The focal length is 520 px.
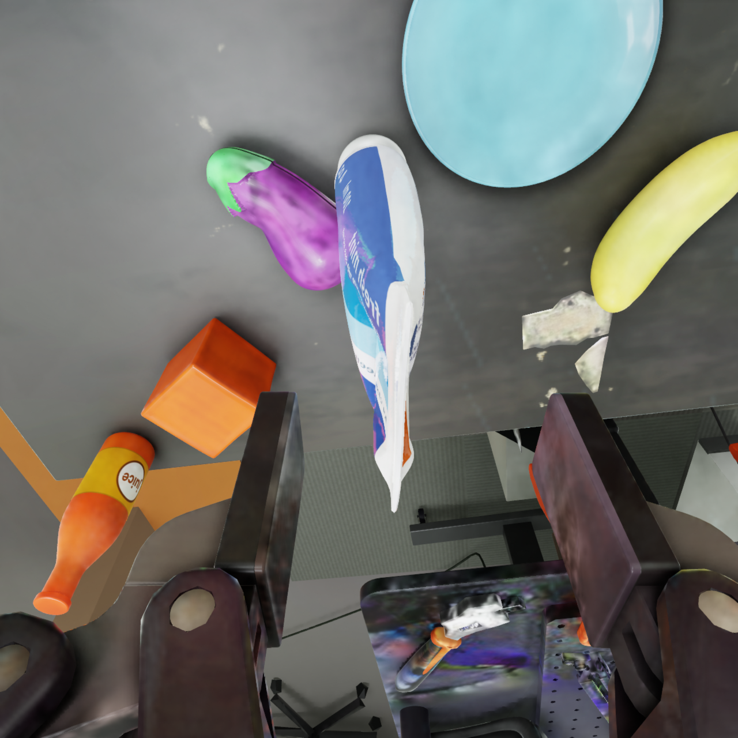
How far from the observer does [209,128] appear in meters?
0.228

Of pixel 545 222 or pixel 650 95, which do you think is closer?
pixel 650 95

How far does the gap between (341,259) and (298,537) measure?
5.221 feet

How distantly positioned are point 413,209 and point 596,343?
0.193 metres

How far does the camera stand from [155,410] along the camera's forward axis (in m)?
0.264

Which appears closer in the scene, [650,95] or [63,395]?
[650,95]

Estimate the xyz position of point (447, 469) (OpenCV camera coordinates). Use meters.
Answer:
(0.219, 0.280, 1.447)

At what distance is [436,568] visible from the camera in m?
1.734

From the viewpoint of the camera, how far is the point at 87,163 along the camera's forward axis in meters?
0.237

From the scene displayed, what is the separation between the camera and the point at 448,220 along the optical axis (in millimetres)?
254

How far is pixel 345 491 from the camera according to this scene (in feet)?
4.917

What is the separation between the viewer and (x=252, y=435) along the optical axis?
8.7 cm

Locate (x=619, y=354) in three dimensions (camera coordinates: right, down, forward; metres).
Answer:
(0.147, -0.009, 0.303)

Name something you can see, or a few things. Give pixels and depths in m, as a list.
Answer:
- orange block (217, 400): 0.262 m
- yellow banana (665, 222): 0.227 m
- toothpaste tube (374, 231): 0.123 m
- purple toy eggplant (295, 211): 0.219 m
- orange juice bottle (76, 535): 0.275 m

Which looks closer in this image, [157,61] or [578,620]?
[157,61]

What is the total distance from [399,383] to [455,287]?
193 millimetres

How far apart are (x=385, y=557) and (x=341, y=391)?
1.506 metres

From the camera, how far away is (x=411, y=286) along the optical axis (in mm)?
97
